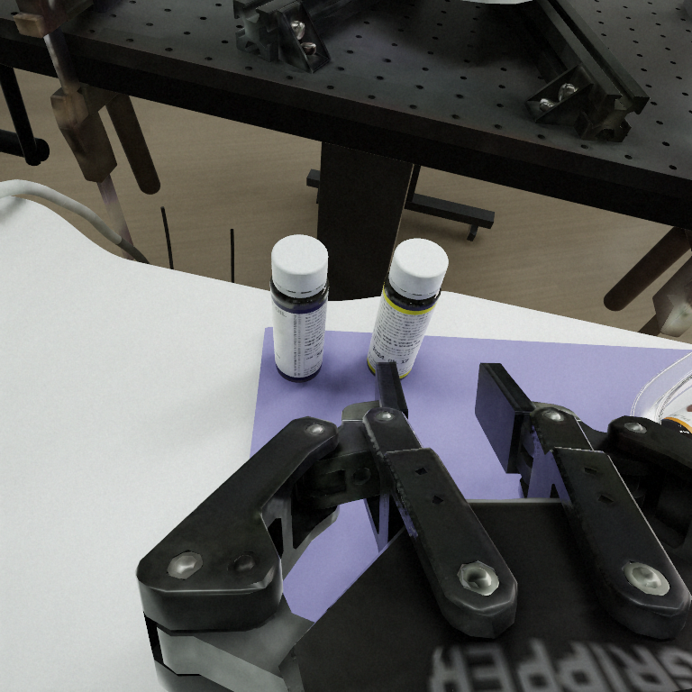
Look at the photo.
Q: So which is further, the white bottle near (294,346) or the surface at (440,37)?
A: I'd go with the surface at (440,37).
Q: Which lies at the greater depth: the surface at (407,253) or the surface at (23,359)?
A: It would be the surface at (23,359).
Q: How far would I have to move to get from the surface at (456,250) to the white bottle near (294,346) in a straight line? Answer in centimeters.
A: Estimated: 126.2 cm.
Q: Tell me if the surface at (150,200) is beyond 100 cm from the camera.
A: yes
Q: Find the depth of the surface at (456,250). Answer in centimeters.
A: The camera is 138.2 cm from the surface at (456,250).
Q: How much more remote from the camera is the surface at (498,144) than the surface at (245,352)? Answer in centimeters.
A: Close to 7.8 cm.
